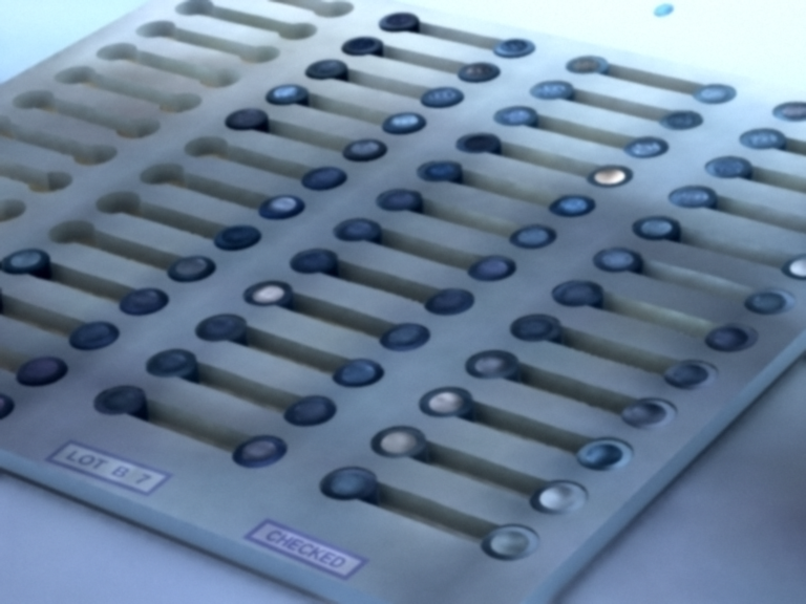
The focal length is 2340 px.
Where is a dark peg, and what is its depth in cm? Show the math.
Pixel: (38, 371)
Opposite edges: (15, 375), (68, 367)
Span in the image = sqrt((68 - 15)**2 + (375 - 367)**2) = 54 px
Physical span ~ 1.1 cm
Distance from the camera = focal length * physical span / span in the image = 2340 * 1.1 / 54 = 47.7 cm
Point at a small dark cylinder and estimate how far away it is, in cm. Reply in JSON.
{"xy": [33, 262], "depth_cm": 52.2}
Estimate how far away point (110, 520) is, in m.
0.45
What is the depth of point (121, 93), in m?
0.61
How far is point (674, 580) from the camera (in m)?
0.41
